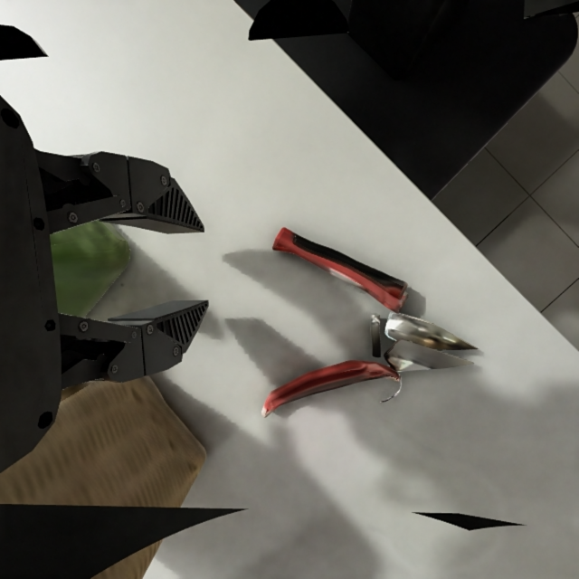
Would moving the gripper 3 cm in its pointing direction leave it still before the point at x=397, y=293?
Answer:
Nope.
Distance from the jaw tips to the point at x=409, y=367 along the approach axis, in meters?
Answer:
0.022 m forward.
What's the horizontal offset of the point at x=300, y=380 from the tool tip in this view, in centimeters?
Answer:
Looks like 7.7 cm right.
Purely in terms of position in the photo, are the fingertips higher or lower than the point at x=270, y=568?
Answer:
The fingertips are higher in the photo.
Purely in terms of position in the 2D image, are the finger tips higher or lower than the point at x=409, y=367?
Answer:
The finger tips are higher in the 2D image.
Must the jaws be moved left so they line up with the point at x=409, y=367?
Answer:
Nope.
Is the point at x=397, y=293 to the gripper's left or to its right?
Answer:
Right, I think.
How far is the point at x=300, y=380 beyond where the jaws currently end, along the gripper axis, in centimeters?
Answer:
Around 1.8 cm forward.
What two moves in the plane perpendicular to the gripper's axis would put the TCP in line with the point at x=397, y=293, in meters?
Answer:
It's 0.146 m right and 0.019 m down in the gripper's frame.
